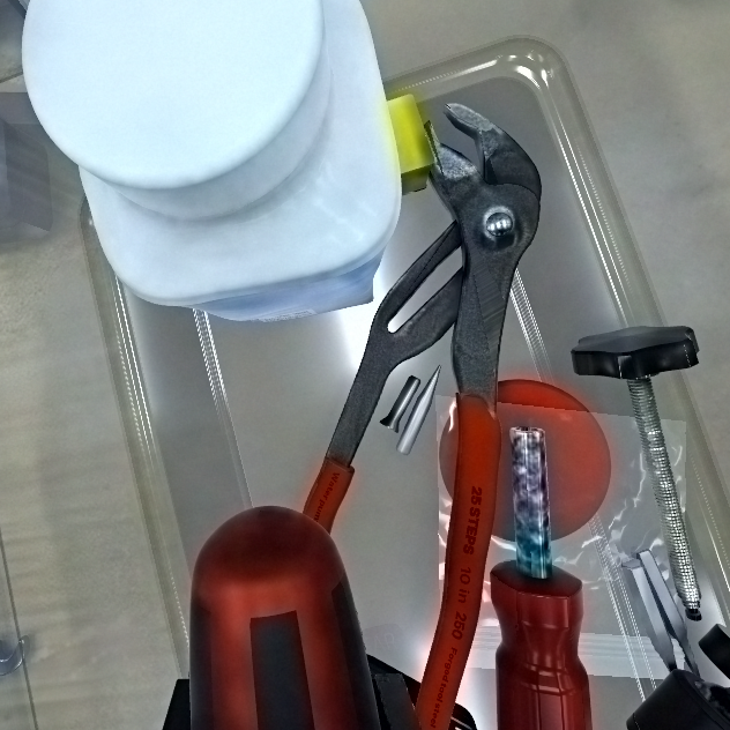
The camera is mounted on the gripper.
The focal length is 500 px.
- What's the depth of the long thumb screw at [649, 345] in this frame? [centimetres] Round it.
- approx. 17 cm
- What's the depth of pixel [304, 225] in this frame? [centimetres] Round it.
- approx. 8 cm
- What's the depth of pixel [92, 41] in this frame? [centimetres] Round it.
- approx. 5 cm
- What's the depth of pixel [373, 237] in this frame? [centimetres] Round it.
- approx. 8 cm
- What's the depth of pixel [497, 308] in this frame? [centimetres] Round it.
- approx. 19 cm
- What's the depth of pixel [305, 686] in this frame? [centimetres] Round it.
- approx. 8 cm
